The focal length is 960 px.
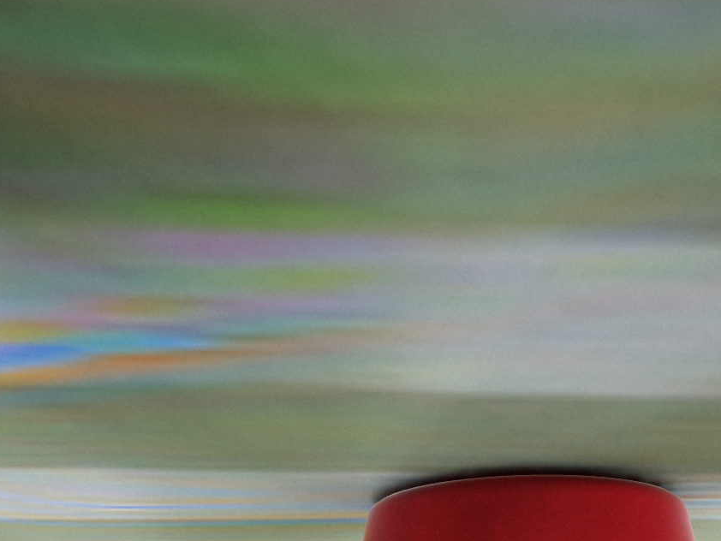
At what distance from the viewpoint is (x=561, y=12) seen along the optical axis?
0.043 m

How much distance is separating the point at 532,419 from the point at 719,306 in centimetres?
3.3

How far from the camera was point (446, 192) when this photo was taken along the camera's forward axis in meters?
0.058

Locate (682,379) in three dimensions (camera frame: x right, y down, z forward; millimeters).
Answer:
(31, 10, 89)

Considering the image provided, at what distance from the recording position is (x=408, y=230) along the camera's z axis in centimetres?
6.3

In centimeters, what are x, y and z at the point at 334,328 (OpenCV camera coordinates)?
(-0.2, 0.5, 7.9)

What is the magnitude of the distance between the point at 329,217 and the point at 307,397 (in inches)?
1.51

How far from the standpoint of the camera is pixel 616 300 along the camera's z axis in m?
0.072

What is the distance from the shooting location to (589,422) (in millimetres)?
103

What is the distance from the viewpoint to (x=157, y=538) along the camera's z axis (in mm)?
174

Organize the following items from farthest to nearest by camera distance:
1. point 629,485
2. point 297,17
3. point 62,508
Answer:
point 62,508 → point 629,485 → point 297,17

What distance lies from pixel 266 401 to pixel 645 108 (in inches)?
2.28

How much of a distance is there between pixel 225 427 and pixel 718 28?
0.075m

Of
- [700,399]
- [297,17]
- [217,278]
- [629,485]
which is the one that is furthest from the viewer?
[629,485]

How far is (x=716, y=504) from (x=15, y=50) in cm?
13.0

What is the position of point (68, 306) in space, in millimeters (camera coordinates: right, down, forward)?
(-22, 3, 75)

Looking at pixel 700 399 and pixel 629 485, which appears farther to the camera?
pixel 629 485

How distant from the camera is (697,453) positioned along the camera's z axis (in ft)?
0.378

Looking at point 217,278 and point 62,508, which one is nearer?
point 217,278

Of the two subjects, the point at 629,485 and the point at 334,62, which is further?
the point at 629,485

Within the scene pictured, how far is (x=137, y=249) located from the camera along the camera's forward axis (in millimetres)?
66

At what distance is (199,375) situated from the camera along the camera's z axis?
0.090 meters
